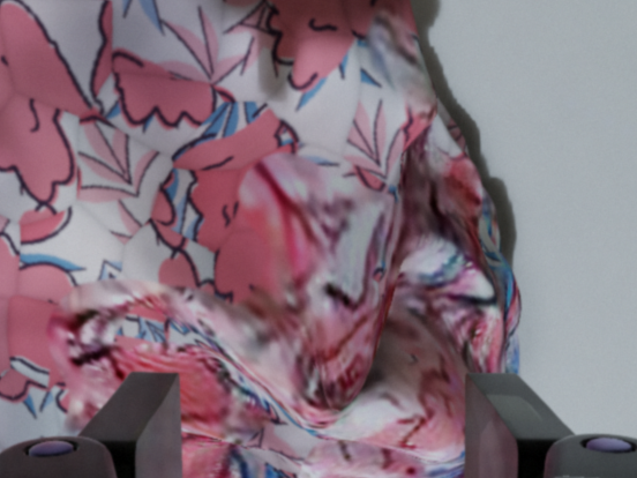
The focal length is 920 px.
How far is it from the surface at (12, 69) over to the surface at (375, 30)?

9.4 cm

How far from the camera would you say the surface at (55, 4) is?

23.7 cm

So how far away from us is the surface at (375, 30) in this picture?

23.3 cm

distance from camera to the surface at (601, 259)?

30.5 cm

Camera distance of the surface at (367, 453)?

24.1 cm

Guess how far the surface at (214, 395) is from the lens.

24.6 cm

